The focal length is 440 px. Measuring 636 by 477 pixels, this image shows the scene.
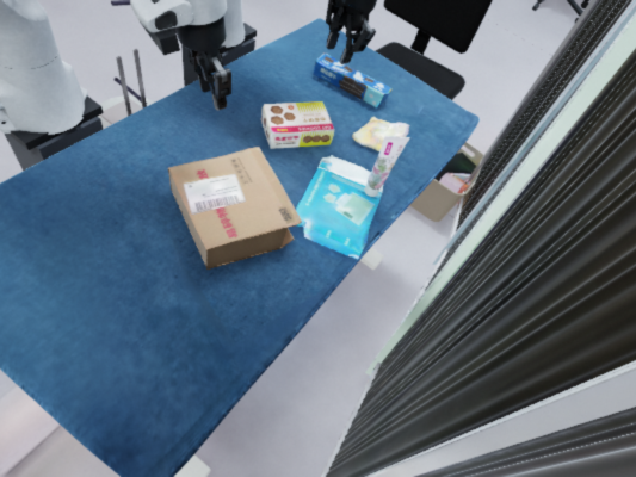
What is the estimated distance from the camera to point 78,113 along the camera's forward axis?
0.940 metres

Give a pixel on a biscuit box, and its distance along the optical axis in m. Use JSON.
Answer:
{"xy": [309, 122], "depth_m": 1.032}

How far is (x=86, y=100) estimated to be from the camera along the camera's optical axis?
0.978m

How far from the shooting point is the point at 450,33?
1.707 meters

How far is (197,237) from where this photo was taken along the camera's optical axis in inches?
31.86

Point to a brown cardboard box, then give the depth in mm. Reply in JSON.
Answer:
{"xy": [242, 204], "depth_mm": 829}

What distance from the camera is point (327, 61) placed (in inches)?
46.73

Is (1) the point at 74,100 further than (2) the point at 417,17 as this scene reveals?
No

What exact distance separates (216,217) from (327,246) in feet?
0.751

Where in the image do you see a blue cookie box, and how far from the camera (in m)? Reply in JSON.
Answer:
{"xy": [350, 81], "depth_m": 1.166}

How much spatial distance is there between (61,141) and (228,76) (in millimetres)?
447

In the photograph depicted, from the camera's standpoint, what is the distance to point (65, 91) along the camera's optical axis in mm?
891

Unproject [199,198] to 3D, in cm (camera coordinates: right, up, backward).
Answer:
(-21.5, 7.3, -82.0)

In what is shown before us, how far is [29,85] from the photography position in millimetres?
834

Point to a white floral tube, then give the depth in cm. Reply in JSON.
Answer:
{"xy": [389, 152], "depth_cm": 88.7}

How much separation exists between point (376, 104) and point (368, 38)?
0.277m

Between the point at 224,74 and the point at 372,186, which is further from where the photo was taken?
the point at 372,186

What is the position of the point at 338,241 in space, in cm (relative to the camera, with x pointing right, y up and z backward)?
(4.2, -0.6, -90.6)

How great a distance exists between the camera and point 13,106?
0.860 meters

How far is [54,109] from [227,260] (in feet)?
1.505

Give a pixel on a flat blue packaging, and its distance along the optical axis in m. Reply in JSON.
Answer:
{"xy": [337, 204], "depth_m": 0.966}
